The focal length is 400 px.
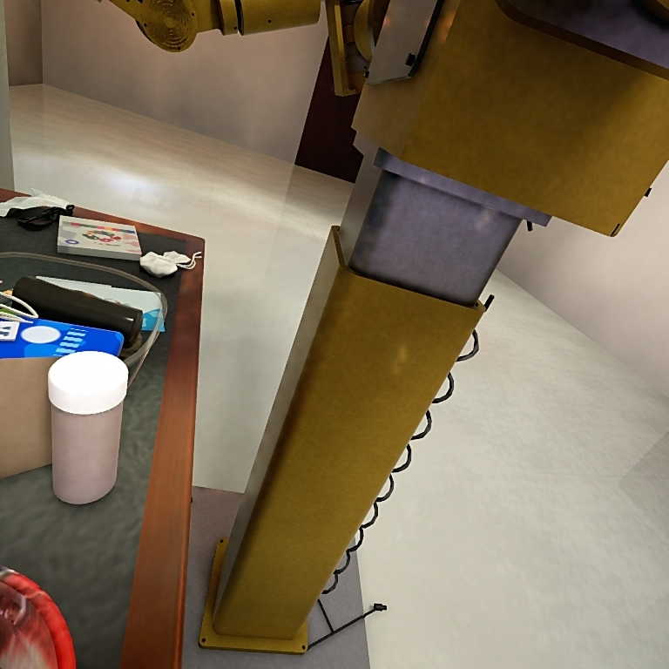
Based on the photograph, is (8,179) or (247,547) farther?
(8,179)

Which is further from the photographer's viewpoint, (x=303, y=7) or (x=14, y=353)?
(x=303, y=7)

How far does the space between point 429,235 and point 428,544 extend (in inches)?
37.99

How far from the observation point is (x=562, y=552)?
1.188 metres

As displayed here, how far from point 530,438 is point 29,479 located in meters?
1.743

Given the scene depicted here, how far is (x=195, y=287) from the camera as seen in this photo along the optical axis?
2.274ft

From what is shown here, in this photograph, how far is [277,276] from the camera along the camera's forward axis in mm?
2234

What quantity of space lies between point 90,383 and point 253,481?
0.400 metres

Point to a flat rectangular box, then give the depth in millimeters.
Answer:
[119,246], 698 millimeters

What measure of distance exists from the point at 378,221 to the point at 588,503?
5.091 ft

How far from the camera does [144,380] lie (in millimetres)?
467

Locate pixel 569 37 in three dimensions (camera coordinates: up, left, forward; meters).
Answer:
(0.126, -0.100, 0.169)

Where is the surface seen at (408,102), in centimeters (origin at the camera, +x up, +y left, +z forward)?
(15.4, -4.9, 26.4)

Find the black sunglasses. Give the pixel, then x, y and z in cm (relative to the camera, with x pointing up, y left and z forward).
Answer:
(32, 222), at (19.3, 52.1, 68.7)

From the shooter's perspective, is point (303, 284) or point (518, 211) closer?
point (518, 211)

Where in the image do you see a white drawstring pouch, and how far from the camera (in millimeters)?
[151,259], 675 millimeters

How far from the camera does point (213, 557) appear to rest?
2.683 ft

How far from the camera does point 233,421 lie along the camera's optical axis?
3.952 ft

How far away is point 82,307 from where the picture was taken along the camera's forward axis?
16.43 inches

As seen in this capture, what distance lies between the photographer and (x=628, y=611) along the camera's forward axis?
1.087 meters
